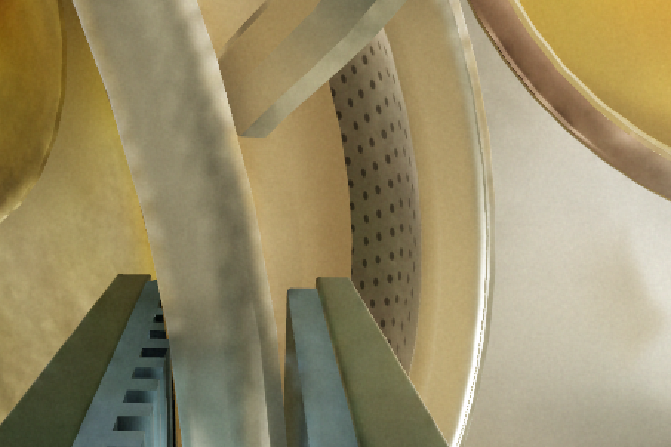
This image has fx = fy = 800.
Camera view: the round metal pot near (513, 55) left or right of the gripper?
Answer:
Right, as far as I can tell.
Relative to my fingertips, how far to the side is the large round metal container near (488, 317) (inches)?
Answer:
For the large round metal container near (488, 317): 1.5 inches to the right.
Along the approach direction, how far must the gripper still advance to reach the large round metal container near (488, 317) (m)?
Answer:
Approximately 0.035 metres.
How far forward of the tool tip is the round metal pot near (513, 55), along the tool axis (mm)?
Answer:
Approximately 71 millimetres.
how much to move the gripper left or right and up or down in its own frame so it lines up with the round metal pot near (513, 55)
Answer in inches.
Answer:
To line the gripper up with the round metal pot near (513, 55) in its own frame, it should move 1.9 inches to the right and 1.3 inches up.
